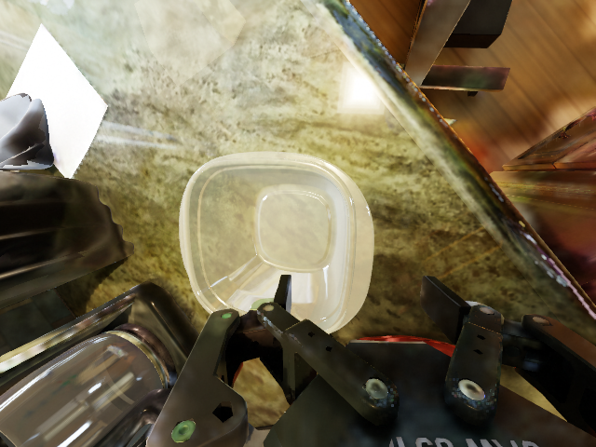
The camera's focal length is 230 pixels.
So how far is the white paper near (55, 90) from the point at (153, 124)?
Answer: 17.9 cm.
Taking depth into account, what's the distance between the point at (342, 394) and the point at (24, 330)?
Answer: 57.7 cm.
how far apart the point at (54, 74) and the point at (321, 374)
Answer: 50.9 cm.
